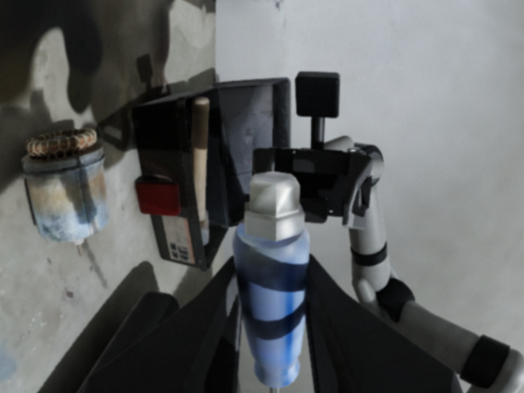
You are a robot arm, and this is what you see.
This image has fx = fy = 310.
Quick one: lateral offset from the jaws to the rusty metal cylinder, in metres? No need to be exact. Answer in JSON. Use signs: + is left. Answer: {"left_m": 0.20}
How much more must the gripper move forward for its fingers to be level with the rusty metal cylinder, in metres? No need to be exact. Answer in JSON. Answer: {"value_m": 0.12}
